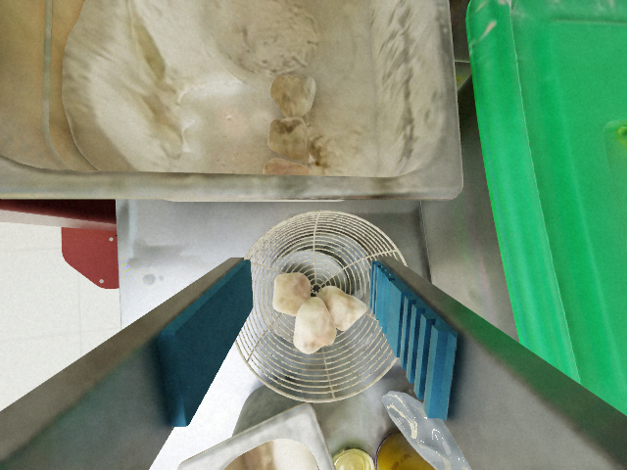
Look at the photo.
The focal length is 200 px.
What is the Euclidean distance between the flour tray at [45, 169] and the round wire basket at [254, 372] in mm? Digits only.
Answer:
185
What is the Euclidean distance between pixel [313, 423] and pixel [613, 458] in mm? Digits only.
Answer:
205
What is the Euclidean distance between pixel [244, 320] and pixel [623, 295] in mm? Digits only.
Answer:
281
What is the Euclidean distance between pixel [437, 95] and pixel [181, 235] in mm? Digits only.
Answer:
298
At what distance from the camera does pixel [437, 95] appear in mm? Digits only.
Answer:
156
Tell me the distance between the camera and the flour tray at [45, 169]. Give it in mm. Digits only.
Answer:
110
